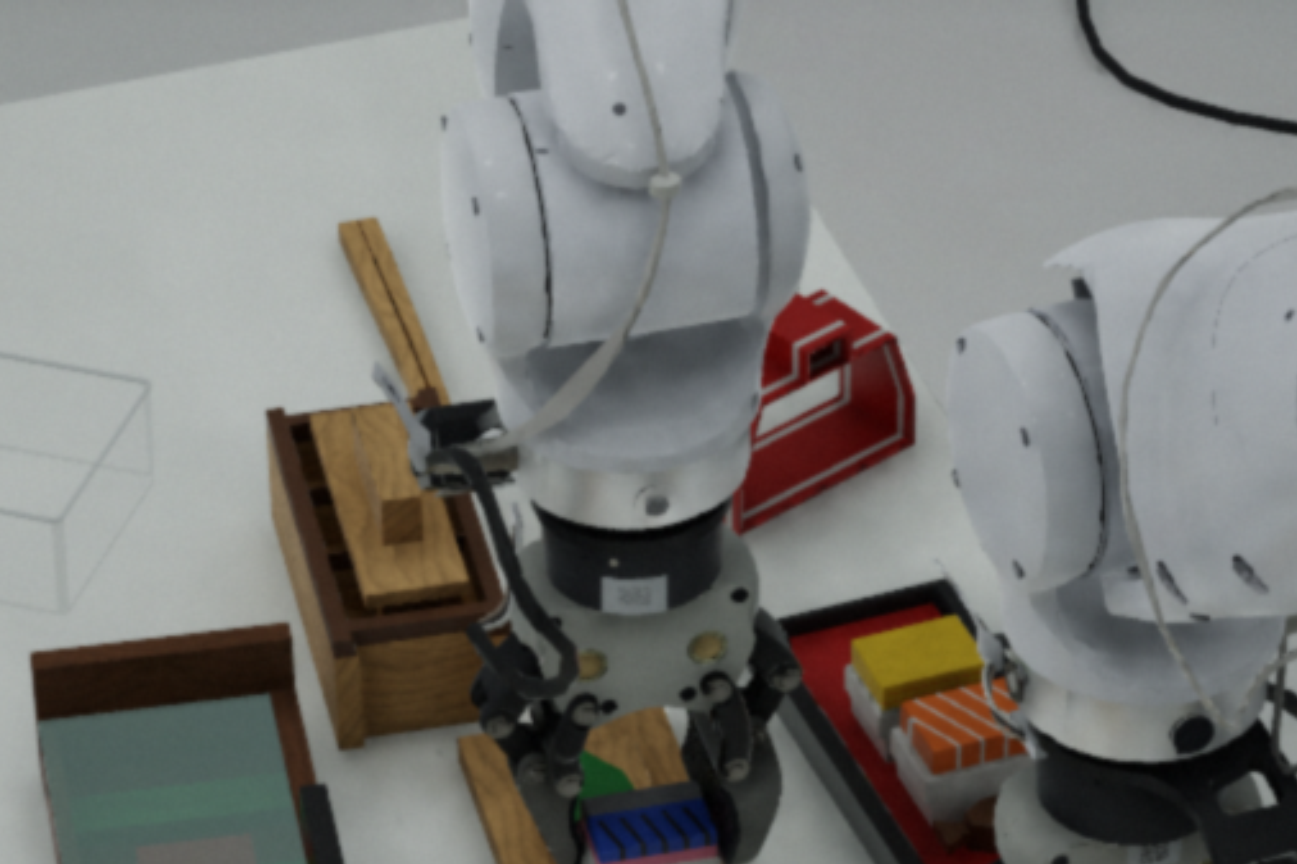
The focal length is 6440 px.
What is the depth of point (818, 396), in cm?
236.1
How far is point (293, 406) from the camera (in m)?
2.362
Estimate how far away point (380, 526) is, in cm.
220.5
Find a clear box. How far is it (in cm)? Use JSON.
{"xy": [24, 506], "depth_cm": 231.5}
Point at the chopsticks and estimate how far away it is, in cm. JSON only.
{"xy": [375, 267], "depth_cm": 241.5}
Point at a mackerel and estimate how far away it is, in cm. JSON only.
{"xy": [657, 826], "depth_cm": 207.2}
